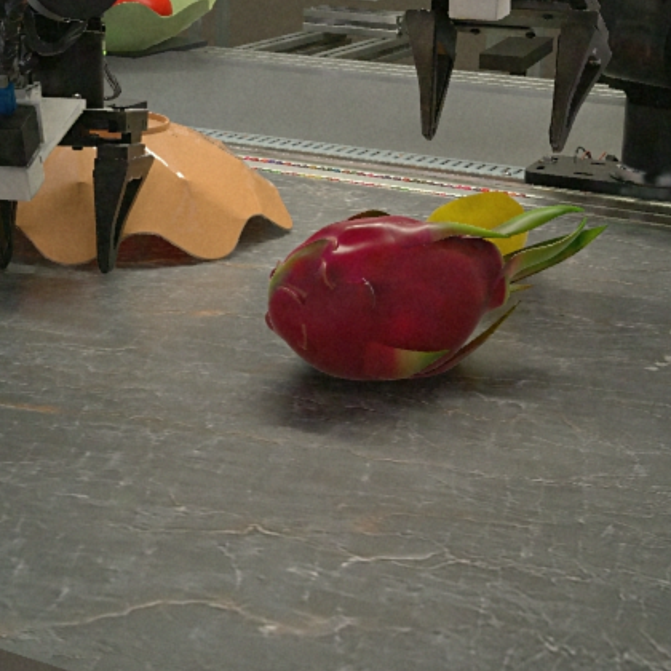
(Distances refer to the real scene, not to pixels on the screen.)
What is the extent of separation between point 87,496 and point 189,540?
0.061 m

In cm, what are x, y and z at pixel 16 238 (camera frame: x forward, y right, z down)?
(101.8, -21.5, -6.5)

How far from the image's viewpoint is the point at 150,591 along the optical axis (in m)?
0.566

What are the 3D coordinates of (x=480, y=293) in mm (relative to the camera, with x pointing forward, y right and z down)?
(778, 75, -22)

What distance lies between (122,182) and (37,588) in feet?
1.283

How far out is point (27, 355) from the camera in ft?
2.639

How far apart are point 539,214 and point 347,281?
0.129m

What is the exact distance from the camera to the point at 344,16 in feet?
6.710

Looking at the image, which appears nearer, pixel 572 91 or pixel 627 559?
pixel 627 559

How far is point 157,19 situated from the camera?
1.725 meters

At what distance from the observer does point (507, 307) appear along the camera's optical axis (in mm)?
910

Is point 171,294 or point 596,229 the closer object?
point 596,229

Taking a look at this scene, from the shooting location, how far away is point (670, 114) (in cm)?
109.8

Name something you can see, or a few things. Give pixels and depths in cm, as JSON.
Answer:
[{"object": "red dragon fruit", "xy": [361, 325], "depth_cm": 74.7}]

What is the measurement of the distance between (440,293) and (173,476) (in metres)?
0.176

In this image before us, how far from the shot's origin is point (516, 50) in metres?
2.414

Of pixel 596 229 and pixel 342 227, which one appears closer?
pixel 342 227

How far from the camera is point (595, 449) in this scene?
2.329ft
